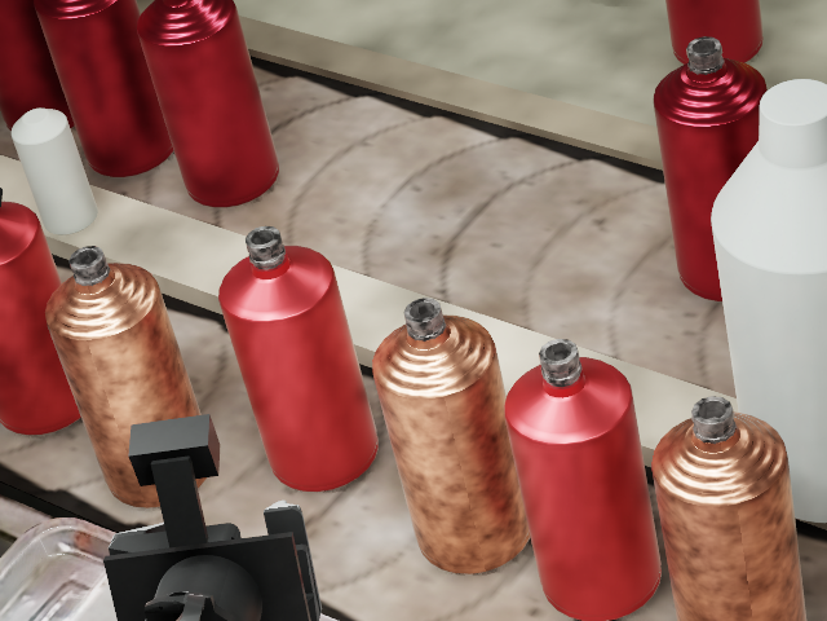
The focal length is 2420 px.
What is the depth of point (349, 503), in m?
1.680
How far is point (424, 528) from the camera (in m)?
1.593
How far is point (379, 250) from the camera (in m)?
1.887
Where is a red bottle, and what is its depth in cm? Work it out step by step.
Position in the image: (318, 381)
Edge pixels: (241, 375), (352, 340)
Size in pixels = sqrt((352 - 241)^2 + (375 - 340)^2) = 116 px
Actual size ≈ 7.9 cm
Depth = focal length * actual size / size in pixels = 2420 * 7.9 / 116 = 164.8 cm
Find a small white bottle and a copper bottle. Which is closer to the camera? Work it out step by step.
Small white bottle: at (45, 167), depth ≈ 190.0 cm
Copper bottle: at (716, 496), depth ≈ 139.0 cm
Compare the depths: 139.0 < 190.0
Closer to the camera: copper bottle
